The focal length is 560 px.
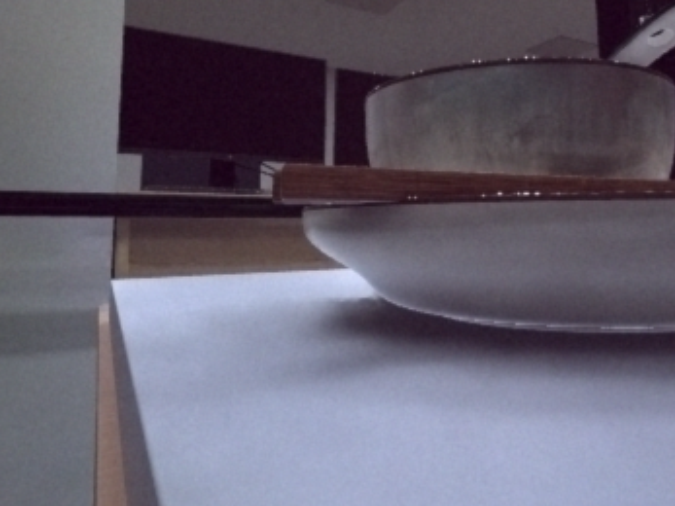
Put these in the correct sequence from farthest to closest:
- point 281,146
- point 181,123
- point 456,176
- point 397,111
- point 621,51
point 281,146
point 181,123
point 397,111
point 621,51
point 456,176

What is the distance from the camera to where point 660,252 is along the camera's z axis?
0.303 feet

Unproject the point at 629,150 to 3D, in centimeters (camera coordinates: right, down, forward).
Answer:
(8.6, -3.0, 15.0)

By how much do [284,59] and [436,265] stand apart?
1.857m

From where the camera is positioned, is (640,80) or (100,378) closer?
(640,80)

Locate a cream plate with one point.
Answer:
[654, 244]

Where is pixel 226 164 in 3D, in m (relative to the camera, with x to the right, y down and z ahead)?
(-0.337, -0.293, 1.907)

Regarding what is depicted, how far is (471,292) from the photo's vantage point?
125 mm

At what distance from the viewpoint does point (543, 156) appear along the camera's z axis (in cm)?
14.9

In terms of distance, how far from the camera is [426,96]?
16.2 cm

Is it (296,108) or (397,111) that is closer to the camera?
(397,111)

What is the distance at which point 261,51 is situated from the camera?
5.987 ft

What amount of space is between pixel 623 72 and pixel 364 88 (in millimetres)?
1884

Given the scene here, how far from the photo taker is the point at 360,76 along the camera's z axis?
1947 mm

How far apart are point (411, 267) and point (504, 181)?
2.9cm

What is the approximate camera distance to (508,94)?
5.83 inches

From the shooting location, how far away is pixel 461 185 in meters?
0.117

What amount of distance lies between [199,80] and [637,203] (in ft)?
5.922
